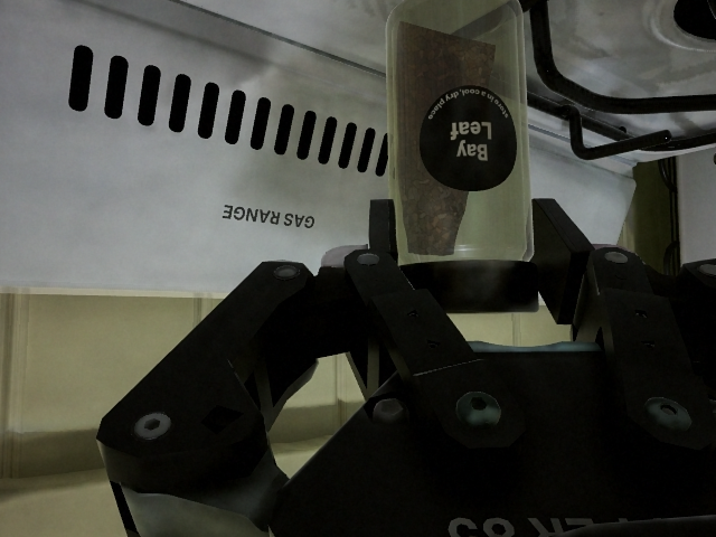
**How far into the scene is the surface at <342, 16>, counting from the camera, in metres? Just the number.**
0.205

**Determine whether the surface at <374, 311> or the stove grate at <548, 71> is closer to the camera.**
surface at <374, 311>

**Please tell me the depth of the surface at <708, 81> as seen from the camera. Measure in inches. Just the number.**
12.6

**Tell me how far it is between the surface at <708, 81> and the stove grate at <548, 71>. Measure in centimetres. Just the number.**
18.7

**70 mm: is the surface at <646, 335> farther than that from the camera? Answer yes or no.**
Yes

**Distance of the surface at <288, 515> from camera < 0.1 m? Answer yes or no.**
Yes

